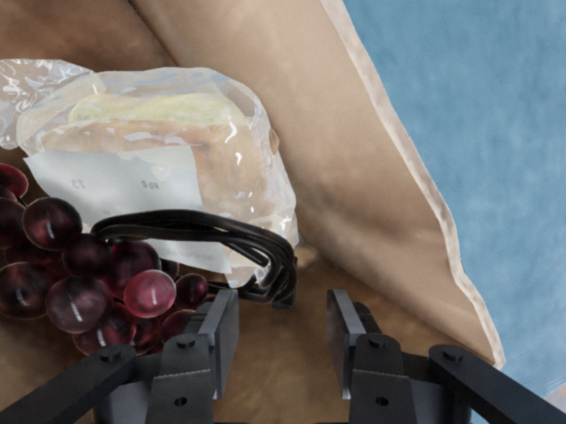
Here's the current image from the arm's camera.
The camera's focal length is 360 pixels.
Next: pixel column 331, row 218 or pixel column 519, row 239, which is closer to the camera? pixel column 331, row 218
Let me know the depth of pixel column 382, row 418. approx. 2.5 inches
Estimate the extra distance from the camera to pixel column 484, row 70 compared with pixel column 73, row 320. approx. 6.9 inches
Find the depth of pixel column 190, row 361. approx. 3.6 inches
Does pixel column 39, row 373 lie beyond 2 inches of the camera? Reply YES or NO. YES
how far is it pixel column 484, row 70 to pixel column 331, row 218 approx. 9.4 inches
